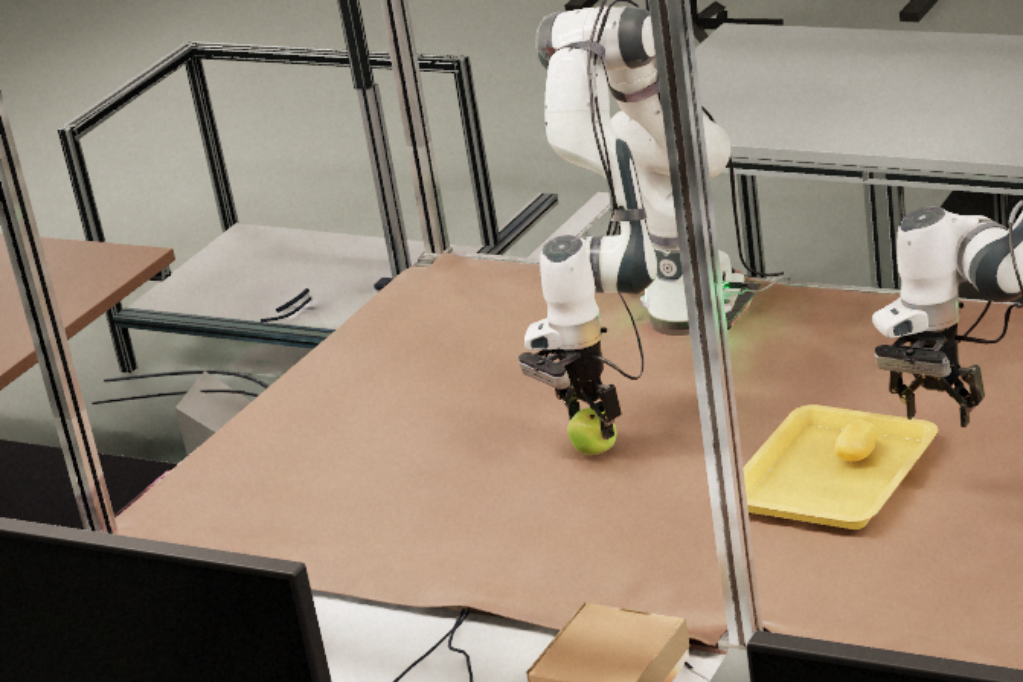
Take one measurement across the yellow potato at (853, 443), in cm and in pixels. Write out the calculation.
Actual span ≈ 8.2 cm
Edge pixels: (840, 457), (873, 424)
Span in the image = √((873 − 840)² + (457 − 424)²) = 47 px
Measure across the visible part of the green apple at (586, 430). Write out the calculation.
Actual span ≈ 8.3 cm
Edge pixels: (570, 419), (609, 447)
Span in the image = √((609 − 570)² + (447 − 419)²) = 48 px
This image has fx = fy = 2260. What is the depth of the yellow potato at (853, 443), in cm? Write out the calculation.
Depth = focal length × actual span / span in the image = 2260 × 8.2 / 47 = 394.3 cm
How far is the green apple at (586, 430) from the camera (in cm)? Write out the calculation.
Depth = focal length × actual span / span in the image = 2260 × 8.3 / 48 = 390.8 cm
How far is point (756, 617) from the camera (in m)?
3.328
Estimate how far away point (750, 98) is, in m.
5.322
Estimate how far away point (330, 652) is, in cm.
351.0
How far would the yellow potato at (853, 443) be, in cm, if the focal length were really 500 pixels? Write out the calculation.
Depth = focal length × actual span / span in the image = 500 × 8.2 / 47 = 87.2 cm
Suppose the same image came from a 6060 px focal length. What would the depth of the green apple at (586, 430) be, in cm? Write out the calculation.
Depth = focal length × actual span / span in the image = 6060 × 8.3 / 48 = 1047.9 cm
